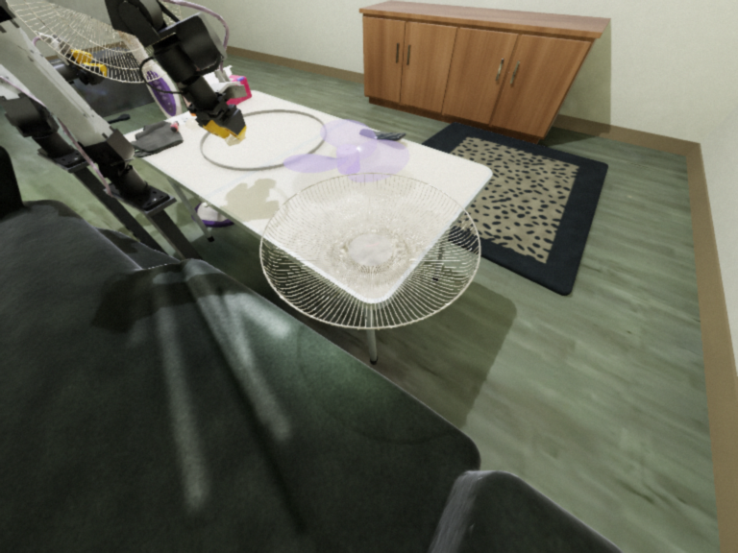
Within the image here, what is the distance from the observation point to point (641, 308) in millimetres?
1108

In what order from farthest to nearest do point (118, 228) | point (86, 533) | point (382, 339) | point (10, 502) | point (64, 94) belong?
point (118, 228) → point (382, 339) → point (64, 94) → point (10, 502) → point (86, 533)

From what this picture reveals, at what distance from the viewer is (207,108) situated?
584 mm

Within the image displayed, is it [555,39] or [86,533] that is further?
[555,39]

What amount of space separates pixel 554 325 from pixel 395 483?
0.952 metres

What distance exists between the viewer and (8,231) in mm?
872

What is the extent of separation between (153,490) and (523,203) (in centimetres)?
183.5

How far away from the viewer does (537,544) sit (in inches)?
10.69

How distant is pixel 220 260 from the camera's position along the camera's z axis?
1.304 m

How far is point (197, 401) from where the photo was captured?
0.547m

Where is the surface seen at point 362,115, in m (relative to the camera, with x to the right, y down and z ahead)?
(-0.056, -1.450, 2.335)

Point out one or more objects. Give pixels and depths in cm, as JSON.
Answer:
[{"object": "wire fan grille", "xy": [360, 246], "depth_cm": 58.3}, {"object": "lilac fan blade", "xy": [356, 154], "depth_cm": 75.2}]

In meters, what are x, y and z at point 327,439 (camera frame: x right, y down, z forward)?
(-0.081, 0.316, 0.503)

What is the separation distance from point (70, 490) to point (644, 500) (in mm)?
1361

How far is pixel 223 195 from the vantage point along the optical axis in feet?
2.410

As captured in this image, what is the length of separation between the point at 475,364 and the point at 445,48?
215.4cm

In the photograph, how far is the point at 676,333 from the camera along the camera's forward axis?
103.8 centimetres

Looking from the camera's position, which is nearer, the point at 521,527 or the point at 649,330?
the point at 521,527
